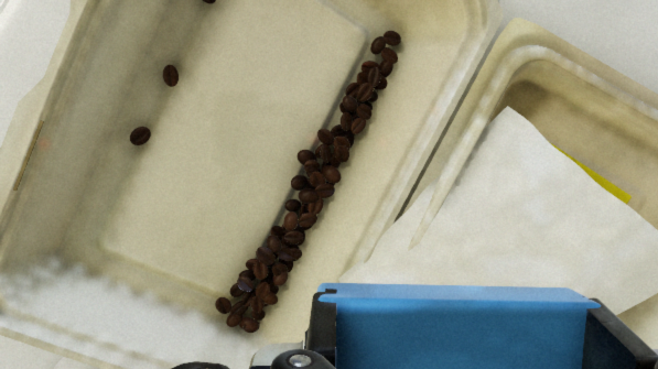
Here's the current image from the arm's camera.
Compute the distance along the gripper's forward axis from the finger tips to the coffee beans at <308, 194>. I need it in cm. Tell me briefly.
14.2 cm forward.
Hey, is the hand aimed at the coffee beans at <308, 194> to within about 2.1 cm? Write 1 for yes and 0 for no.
0
